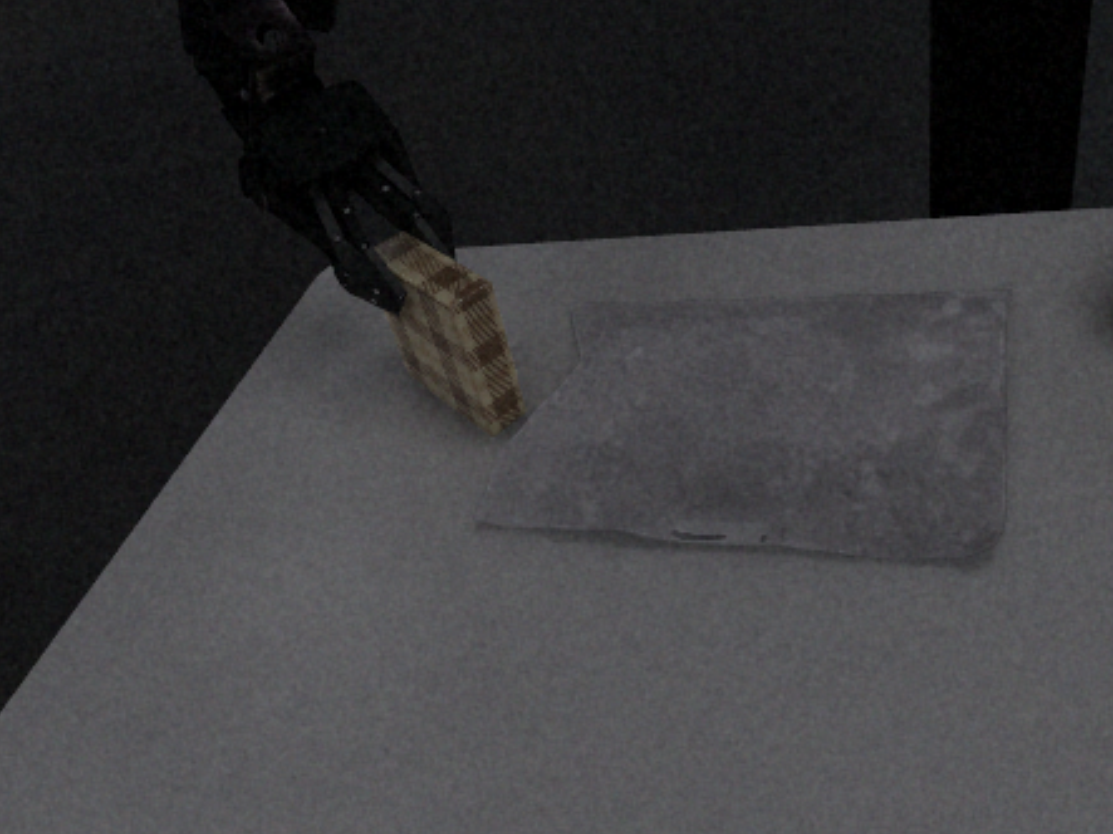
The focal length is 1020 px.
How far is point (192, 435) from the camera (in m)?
2.190
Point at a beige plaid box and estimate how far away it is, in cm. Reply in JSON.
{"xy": [440, 337], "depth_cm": 61.2}
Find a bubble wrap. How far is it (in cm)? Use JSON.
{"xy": [905, 375], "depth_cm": 58.5}
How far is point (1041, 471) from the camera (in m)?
0.512
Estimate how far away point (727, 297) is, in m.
0.693
